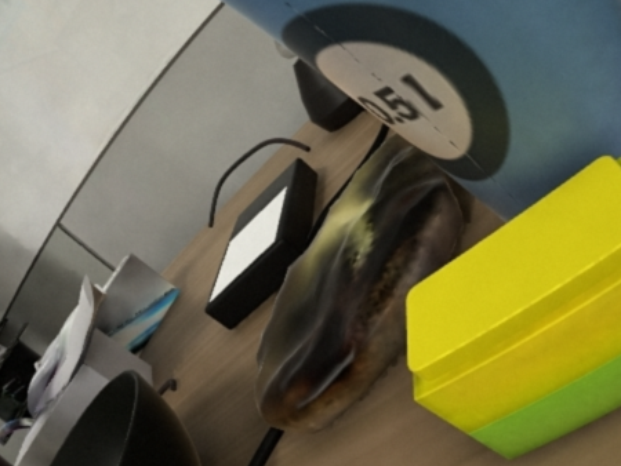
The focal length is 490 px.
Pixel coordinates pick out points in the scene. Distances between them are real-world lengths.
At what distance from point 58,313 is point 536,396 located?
37.45 inches

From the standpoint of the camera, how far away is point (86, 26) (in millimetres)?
600

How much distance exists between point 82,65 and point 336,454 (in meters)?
0.653

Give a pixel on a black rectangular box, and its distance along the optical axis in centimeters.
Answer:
(247, 270), 31.2 centimeters

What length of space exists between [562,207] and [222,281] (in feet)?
0.901

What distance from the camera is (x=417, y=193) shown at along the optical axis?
209 millimetres

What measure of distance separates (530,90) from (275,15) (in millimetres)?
55

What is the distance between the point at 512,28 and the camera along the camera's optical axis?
0.265 feet

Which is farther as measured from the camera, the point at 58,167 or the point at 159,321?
the point at 58,167

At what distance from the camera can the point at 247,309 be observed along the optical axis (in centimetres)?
32.7

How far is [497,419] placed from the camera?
100 mm

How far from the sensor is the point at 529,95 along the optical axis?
0.293ft

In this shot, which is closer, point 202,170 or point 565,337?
point 565,337

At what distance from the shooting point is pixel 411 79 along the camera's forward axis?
94mm

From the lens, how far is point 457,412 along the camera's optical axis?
0.099 m

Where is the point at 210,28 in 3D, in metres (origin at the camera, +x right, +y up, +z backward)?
(-0.137, 0.265, -0.599)

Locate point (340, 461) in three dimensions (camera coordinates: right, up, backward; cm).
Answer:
(0.9, -8.2, -16.4)

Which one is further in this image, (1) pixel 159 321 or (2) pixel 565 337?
(1) pixel 159 321
